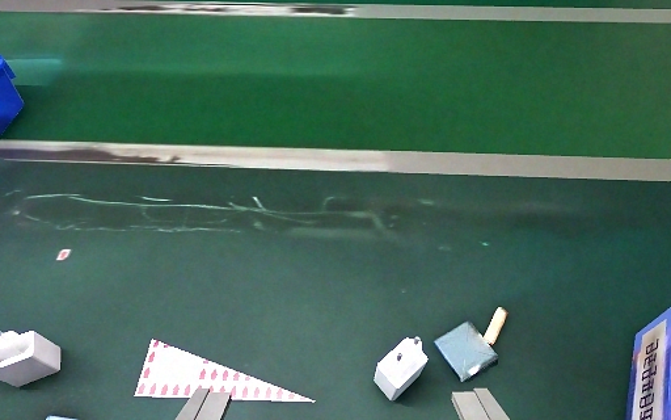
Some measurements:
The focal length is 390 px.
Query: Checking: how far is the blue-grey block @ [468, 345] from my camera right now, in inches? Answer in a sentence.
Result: Seen from the camera, the blue-grey block @ [468, 345] lies at a depth of 14.4 inches.
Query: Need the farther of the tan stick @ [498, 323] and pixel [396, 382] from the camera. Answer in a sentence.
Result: Between the tan stick @ [498, 323] and pixel [396, 382], the one lying at greater depth is the tan stick @ [498, 323].
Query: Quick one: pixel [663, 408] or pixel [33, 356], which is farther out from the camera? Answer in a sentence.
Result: When pixel [33, 356] and pixel [663, 408] are compared by camera distance, the farther is pixel [33, 356].
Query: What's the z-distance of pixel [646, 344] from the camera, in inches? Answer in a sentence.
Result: From the viewpoint of this photo, pixel [646, 344] is 13.7 inches away.
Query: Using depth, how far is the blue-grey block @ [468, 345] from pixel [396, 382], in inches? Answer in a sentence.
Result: Pixel [396, 382] lies at a distance from the blue-grey block @ [468, 345] of about 3.7 inches.
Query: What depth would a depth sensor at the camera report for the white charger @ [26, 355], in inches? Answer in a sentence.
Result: The camera sees the white charger @ [26, 355] at a depth of 12.9 inches.
